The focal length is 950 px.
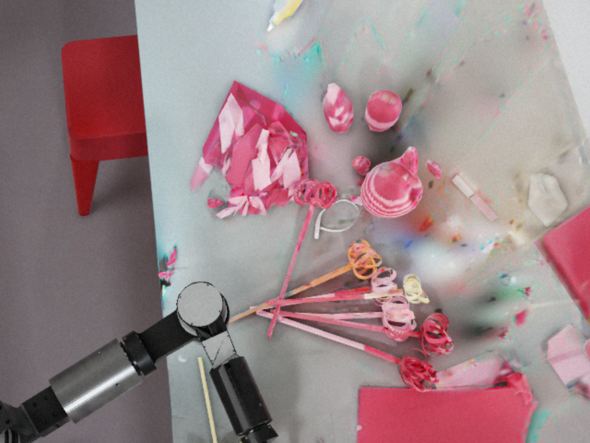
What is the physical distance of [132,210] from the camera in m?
2.738

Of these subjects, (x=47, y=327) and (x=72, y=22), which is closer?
(x=47, y=327)

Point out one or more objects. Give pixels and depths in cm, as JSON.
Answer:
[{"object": "red paper flower", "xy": [431, 341], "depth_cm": 183.8}, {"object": "paper scrap", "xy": [249, 141], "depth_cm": 198.0}, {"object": "orange paper flower", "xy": [367, 265], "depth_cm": 189.6}, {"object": "small pink sheet", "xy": [488, 365], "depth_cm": 191.1}, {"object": "pink scrap", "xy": [559, 353], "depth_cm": 192.6}]

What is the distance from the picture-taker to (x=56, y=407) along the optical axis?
60.48 inches

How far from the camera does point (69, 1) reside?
292.0 centimetres

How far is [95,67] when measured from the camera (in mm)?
2371

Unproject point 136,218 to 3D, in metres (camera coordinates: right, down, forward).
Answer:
(-0.452, -0.009, 2.732)

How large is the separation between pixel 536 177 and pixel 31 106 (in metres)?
1.526

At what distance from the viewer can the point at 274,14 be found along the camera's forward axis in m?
2.078

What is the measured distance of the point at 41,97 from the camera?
111.09 inches

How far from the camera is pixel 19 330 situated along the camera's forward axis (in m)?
2.617

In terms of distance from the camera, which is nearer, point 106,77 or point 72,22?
point 106,77

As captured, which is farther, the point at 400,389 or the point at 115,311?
the point at 115,311

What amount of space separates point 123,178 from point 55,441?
2.482ft

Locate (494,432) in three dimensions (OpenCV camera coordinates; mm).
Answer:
(390, 411, 1864)

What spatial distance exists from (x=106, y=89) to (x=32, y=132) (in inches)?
20.87

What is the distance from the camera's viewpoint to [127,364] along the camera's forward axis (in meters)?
1.542

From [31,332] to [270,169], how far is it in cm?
100.3
